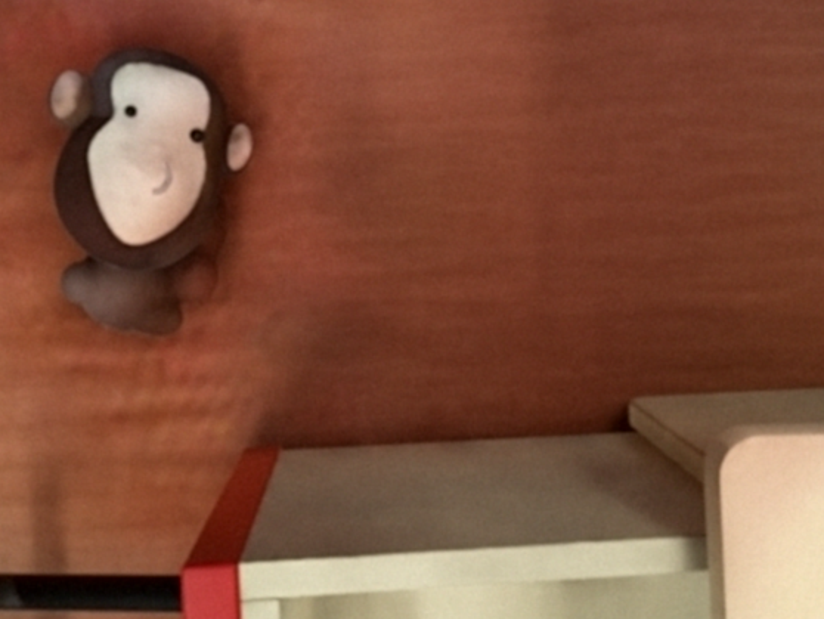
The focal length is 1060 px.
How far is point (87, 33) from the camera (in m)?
0.24
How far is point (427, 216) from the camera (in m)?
0.25
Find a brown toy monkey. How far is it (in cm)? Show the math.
Position in the image: (183, 141)
Endpoints: (144, 47), (163, 336)
Size in pixels = √((163 - 144)² + (336 - 47)²) = 290 px
Actual size ≈ 6.2 cm
Depth = focal length · actual size / size in pixels = 1060 · 6.2 / 290 = 22.7 cm
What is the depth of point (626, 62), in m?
0.26
